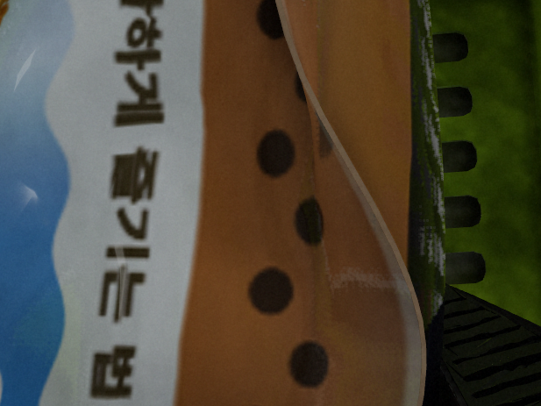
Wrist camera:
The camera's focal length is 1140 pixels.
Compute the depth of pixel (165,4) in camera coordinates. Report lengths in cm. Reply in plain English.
That's 12.2 centimeters.

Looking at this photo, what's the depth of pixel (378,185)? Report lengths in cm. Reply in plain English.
The depth is 12.0 centimeters.

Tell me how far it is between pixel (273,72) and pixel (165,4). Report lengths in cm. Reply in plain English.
Around 1.5 centimeters, point to point.

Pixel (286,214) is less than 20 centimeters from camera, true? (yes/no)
yes

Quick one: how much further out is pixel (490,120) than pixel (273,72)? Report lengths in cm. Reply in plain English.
Estimated 17.3 centimeters.

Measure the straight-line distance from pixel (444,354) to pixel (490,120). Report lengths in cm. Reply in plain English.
I'd say 16.4 centimeters.

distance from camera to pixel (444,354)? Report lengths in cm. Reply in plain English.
Around 13.4 centimeters.

